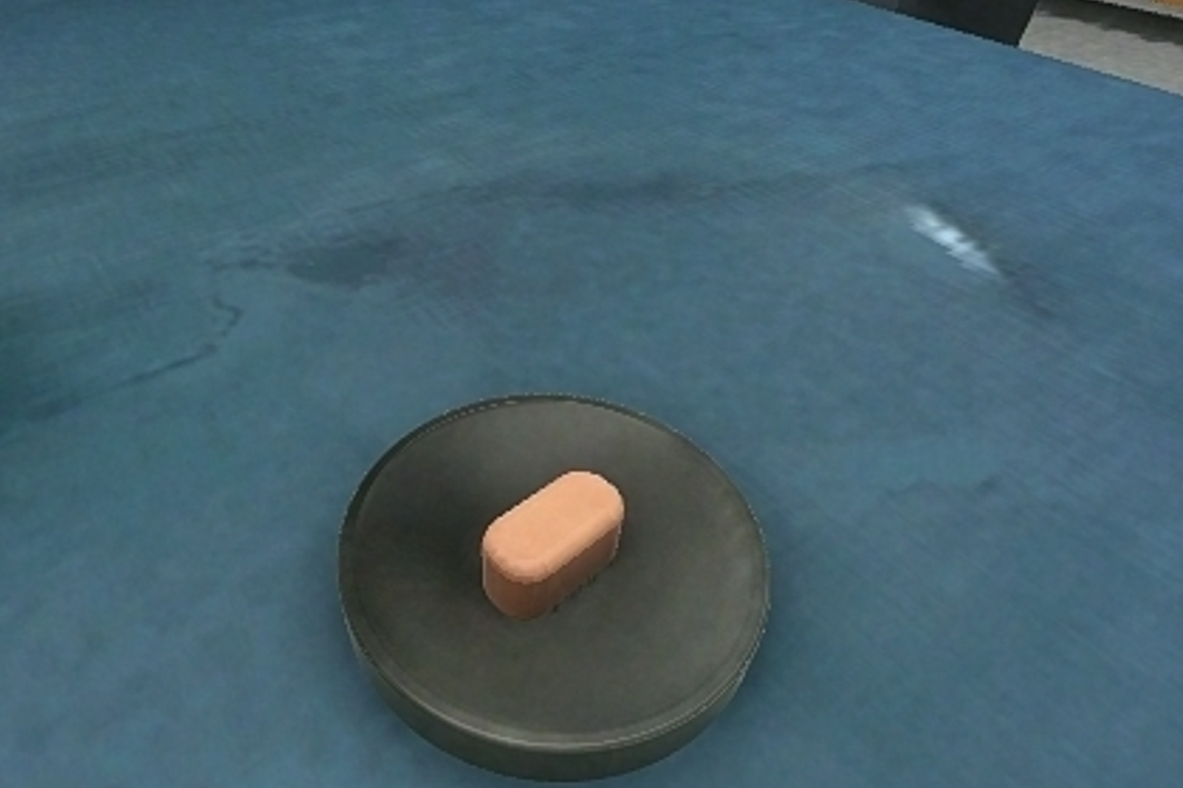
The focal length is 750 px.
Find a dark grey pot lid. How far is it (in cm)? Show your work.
Location: (458, 554)
Endpoints: (339, 587), (770, 587)
Size in the image = 770 - 339 = 431 px
Physical size ≈ 5.5 cm
Distance = focal length · physical size / size in the image = 750 · 5.5 / 431 = 9.6 cm
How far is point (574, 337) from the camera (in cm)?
14.6
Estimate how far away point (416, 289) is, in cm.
15.8
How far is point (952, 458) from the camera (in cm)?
12.2
